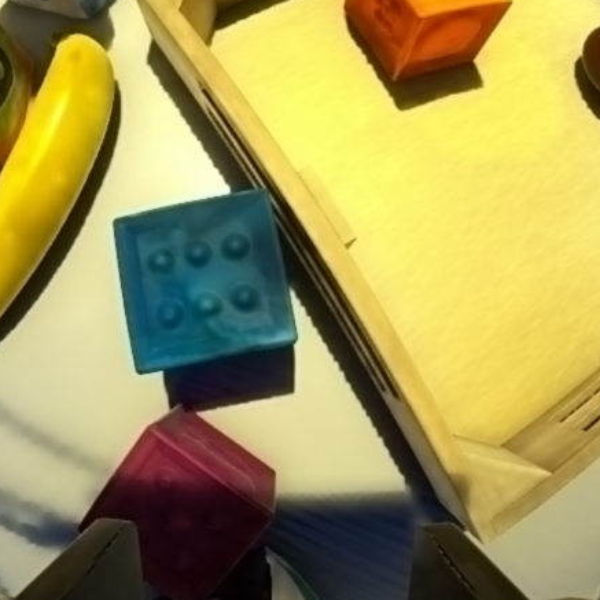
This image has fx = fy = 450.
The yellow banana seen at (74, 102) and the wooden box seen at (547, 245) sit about 23 centimeters from each other.
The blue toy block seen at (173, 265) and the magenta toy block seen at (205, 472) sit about 7 centimeters from each other.
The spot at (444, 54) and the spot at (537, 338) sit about 15 centimeters from each other.
